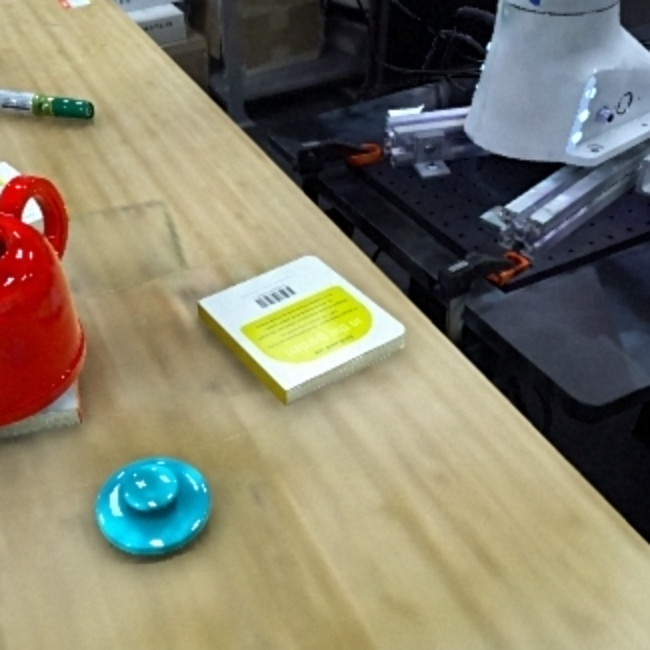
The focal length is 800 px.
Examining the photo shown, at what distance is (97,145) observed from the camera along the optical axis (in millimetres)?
699

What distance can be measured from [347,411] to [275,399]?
41mm

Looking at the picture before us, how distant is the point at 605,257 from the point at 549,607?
55.8 centimetres

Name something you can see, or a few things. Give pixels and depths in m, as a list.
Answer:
- teal teapot lid (137, 503): 0.369 m
- white book (285, 329): 0.486 m

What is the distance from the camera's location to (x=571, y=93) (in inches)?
32.36

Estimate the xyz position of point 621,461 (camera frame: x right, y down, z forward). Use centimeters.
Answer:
(55.8, 26.3, 161.7)

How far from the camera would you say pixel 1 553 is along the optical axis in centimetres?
37.0

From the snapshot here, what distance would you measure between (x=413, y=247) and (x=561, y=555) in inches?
20.47

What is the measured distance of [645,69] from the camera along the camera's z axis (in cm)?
86.7

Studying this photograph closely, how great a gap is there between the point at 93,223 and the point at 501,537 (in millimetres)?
378

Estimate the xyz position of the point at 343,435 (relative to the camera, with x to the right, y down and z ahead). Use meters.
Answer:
(0.009, 0.060, 0.439)

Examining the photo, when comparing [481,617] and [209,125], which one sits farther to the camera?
[209,125]

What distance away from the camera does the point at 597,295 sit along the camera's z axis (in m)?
0.807

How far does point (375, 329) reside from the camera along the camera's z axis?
0.488m

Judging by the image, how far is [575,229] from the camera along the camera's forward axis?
0.867 meters

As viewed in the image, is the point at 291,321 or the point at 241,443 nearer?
the point at 241,443

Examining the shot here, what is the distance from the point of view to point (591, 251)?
841 mm

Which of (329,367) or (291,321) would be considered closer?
(329,367)
